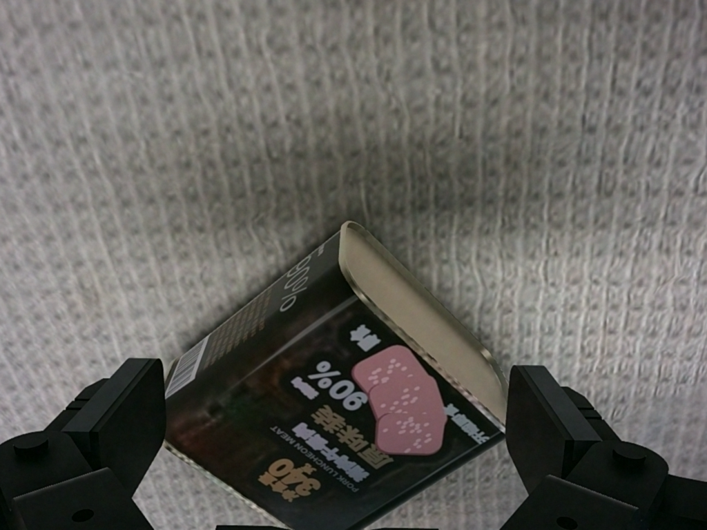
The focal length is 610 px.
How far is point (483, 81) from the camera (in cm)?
19.2
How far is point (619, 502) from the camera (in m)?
0.081
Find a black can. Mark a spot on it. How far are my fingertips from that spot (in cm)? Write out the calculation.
Where the fingertips would meet: pixel (337, 389), depth ≈ 15.1 cm
Black can: pixel (397, 412), depth ≈ 20.1 cm
Ahead = object depth - fingertip depth = 20.1 - 15.1 = 5.0 cm
Right of the fingertips ≈ 1.9 cm
Down from the fingertips ≈ 1.8 cm
Total distance = √(ahead² + right² + down²) = √(5.0² + 1.9² + 1.8²) = 5.6 cm
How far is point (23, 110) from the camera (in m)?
0.199
